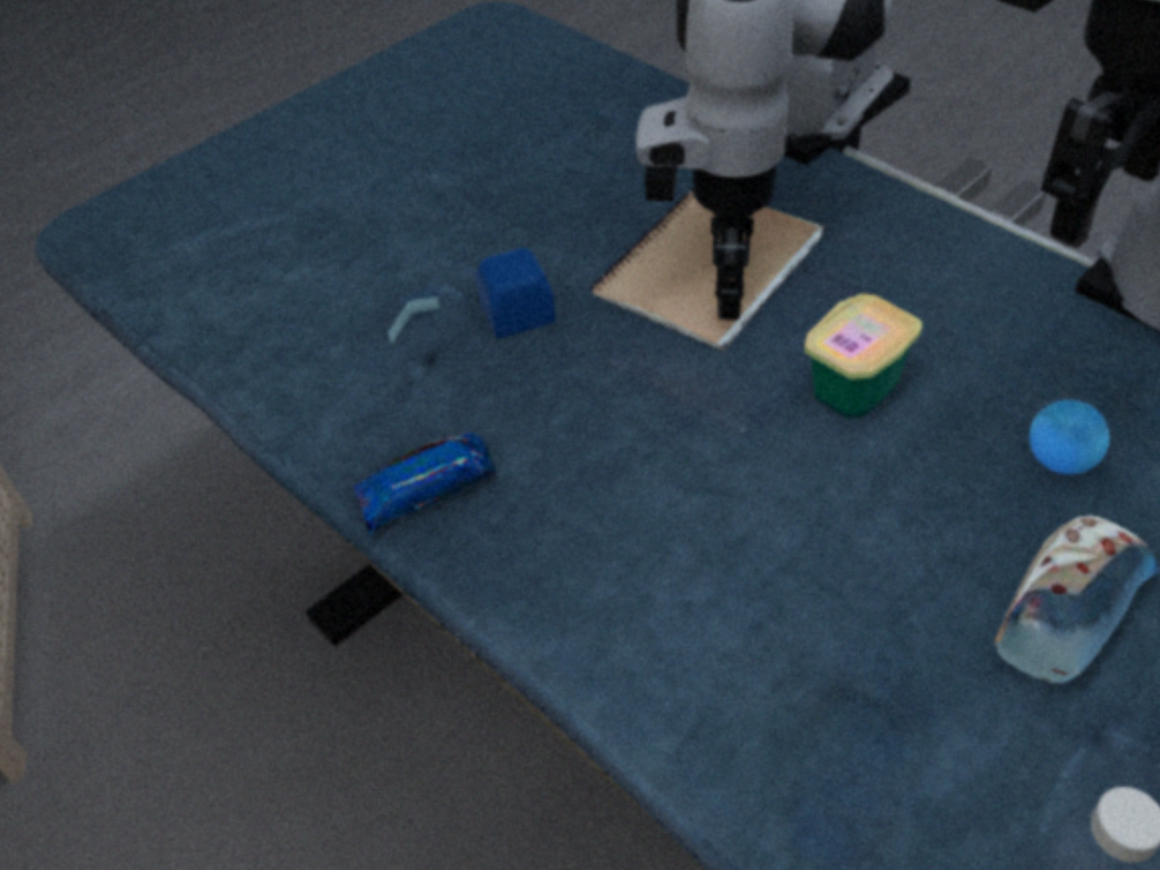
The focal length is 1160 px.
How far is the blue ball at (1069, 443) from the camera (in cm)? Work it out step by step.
Actual size ≈ 6.0 cm
Edge pixels: (1069, 400), (1069, 473)
Apparent size = 473 - 400 = 73 px
Depth = focal length * actual size / apparent size = 1160 * 6.0 / 73 = 95.3 cm
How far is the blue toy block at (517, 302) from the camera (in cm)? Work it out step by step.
Actual size ≈ 8.0 cm
Edge pixels: (503, 252), (526, 331)
Apparent size = sqrt((526 - 503)^2 + (331 - 252)^2) = 82 px
Depth = focal length * actual size / apparent size = 1160 * 8.0 / 82 = 113.2 cm
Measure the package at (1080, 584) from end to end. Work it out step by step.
Actual size ≈ 13.8 cm
Edge pixels: (1015, 667), (1125, 528)
Apparent size = sqrt((1125 - 1015)^2 + (667 - 528)^2) = 177 px
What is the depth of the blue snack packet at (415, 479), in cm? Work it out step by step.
Actual size ≈ 12.1 cm
Edge pixels: (359, 505), (487, 447)
Apparent size = sqrt((487 - 359)^2 + (505 - 447)^2) = 141 px
Depth = focal length * actual size / apparent size = 1160 * 12.1 / 141 = 99.5 cm
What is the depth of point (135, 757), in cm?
165.0
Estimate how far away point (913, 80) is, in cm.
278.6
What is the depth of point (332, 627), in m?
1.75
